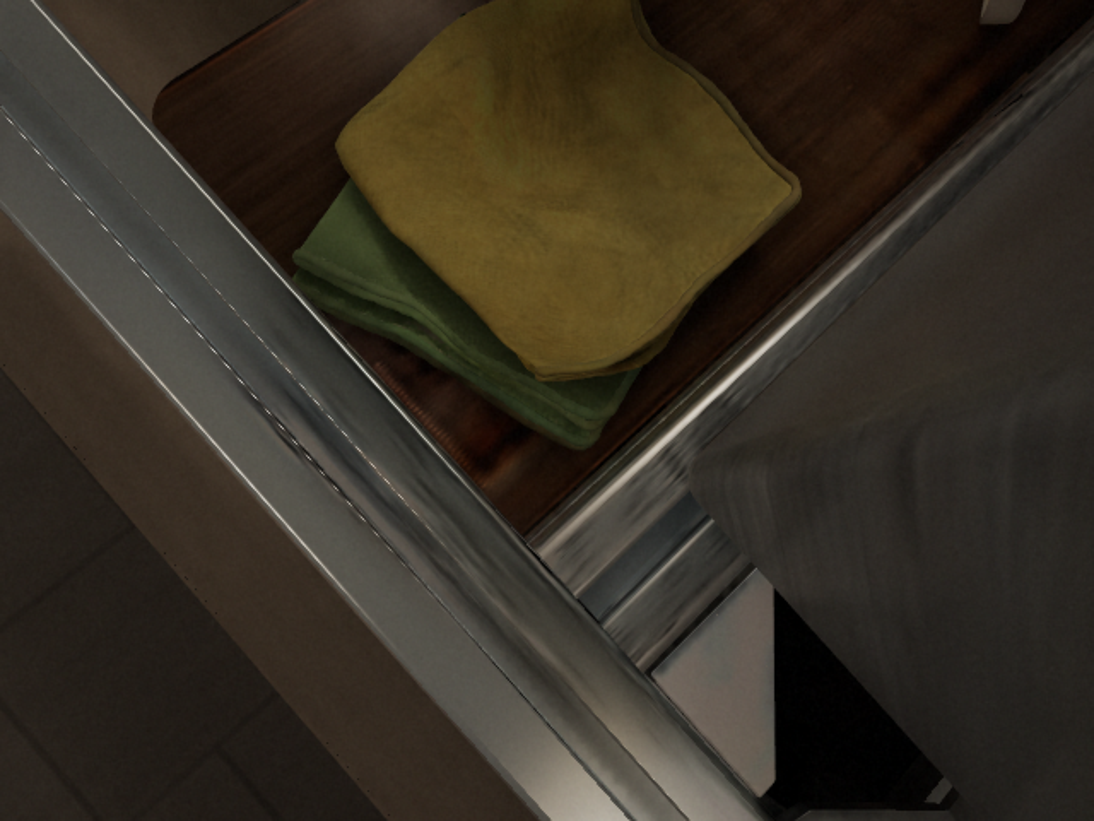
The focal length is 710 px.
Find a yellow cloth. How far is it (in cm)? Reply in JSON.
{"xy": [537, 129], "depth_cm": 20.8}
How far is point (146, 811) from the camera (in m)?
0.925
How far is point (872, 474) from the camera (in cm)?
10.2
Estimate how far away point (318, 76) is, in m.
0.219
